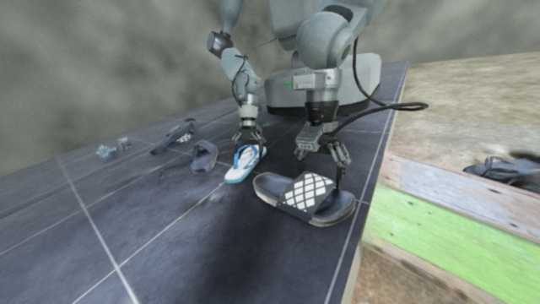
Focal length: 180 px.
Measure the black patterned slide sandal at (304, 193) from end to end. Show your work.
True span ≈ 26.2 cm
Opposite edges: (262, 173), (349, 215)
Span in pixels = √((349 − 262)² + (215 − 173)²) = 97 px
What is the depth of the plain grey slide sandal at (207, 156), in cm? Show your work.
True span ≈ 11.1 cm
Opposite edges: (192, 156), (216, 157)
Span in pixels = √((216 − 192)² + (157 − 156)²) = 24 px
Depth = focal length × true span ÷ span in pixels = 180 × 11.1 ÷ 24 = 83.2 cm
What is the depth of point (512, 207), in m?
0.407
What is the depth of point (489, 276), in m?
0.299
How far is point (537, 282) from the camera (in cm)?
29.2
